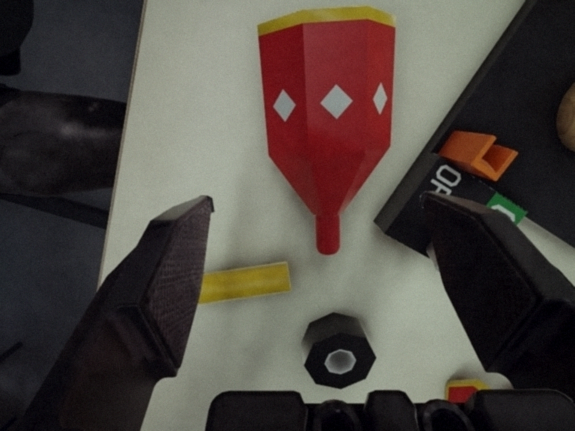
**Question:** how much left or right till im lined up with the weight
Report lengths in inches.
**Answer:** 0.9 to the right

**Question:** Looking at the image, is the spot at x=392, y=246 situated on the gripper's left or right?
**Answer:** right

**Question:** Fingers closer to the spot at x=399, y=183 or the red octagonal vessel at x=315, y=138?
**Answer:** red octagonal vessel

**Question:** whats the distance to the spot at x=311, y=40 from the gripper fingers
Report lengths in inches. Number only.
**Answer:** 2.3

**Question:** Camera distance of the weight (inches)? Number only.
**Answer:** 8.1

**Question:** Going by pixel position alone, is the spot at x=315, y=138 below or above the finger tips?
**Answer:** above

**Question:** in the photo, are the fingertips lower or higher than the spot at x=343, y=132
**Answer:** lower

